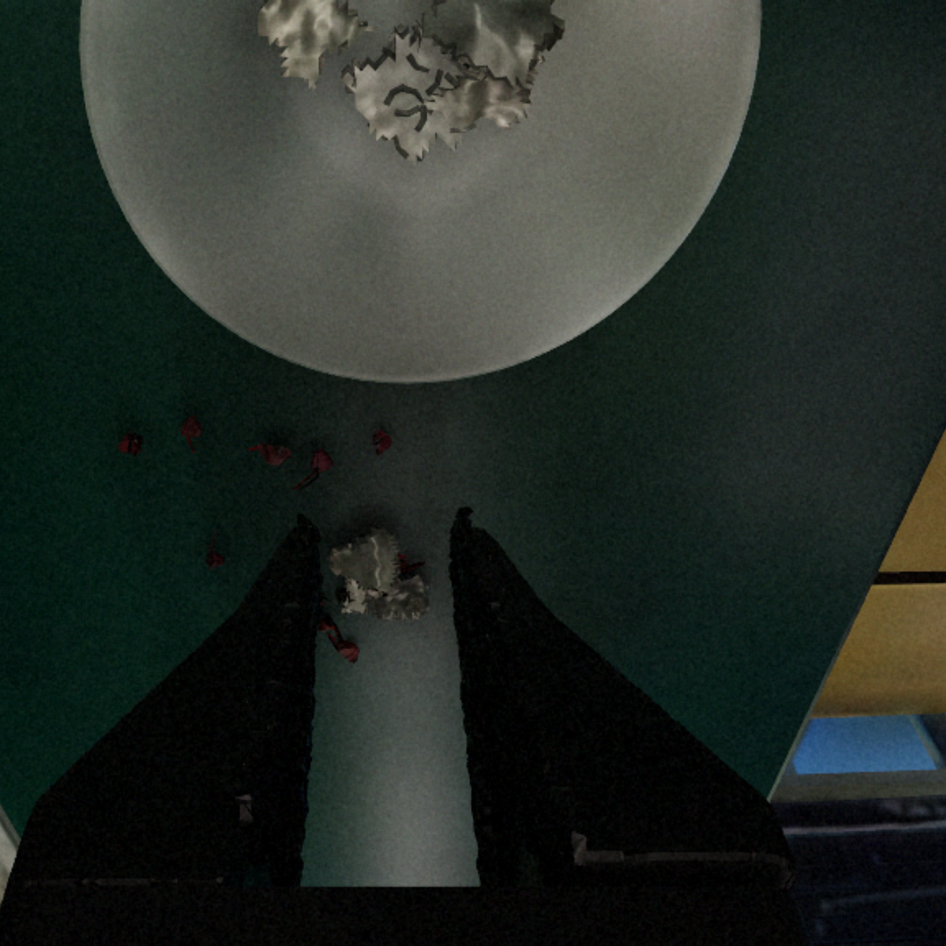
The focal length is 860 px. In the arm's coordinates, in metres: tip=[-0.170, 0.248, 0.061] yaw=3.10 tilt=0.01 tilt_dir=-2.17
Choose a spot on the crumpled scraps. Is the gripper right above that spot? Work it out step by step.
Crumpled scraps: pixel (298, 17)
Spot straight below the gripper: (379, 340)
Error right in the picture ≈ -0.013 m
Error up in the picture ≈ 0.079 m
Picture right, in the arm's axes = (cos(yaw), sin(yaw)) = (cos(3.10), sin(3.10)) = (-0.999, 0.042)
Picture up, in the arm's axes = (-sin(yaw), cos(yaw)) = (-0.042, -0.999)
Move = error right * picture right + error up * picture up = -0.013 * (-0.999, 0.042) + 0.079 * (-0.042, -0.999) = (0.010, -0.079) m
Target = tip + move = (-0.170, 0.248) + (0.010, -0.079) = (-0.160, 0.169) m
Distance to move = sqrt(0.010^2 + (-0.079)^2) = 0.080 m
Lined up (within 0.02 m)? 0.080 >= 0.02, so no
